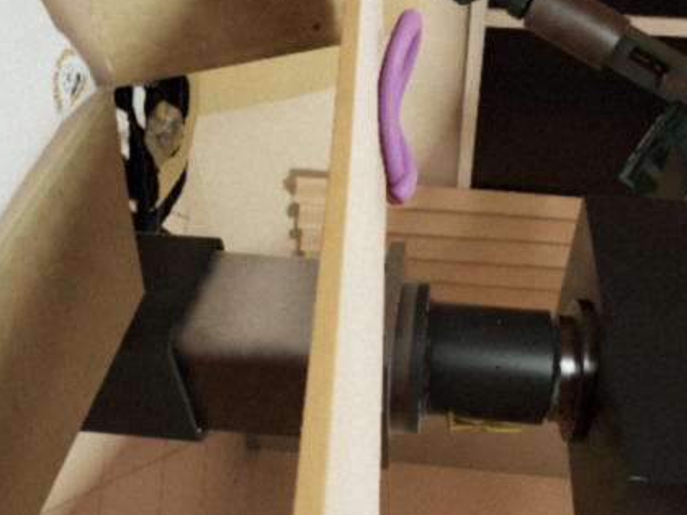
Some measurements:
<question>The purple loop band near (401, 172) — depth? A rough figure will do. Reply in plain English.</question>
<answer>The purple loop band near (401, 172) has a depth from the camera of 20 centimeters.</answer>
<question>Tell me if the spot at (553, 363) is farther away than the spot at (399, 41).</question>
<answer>yes</answer>
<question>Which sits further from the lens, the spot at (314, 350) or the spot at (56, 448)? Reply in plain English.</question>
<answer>Of the pair the spot at (56, 448) and the spot at (314, 350), the one farther out is the spot at (56, 448).</answer>
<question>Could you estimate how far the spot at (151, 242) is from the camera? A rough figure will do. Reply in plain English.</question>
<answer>From the lens, the spot at (151, 242) is about 61 centimeters away.</answer>
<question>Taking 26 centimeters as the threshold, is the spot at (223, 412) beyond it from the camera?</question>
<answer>yes</answer>
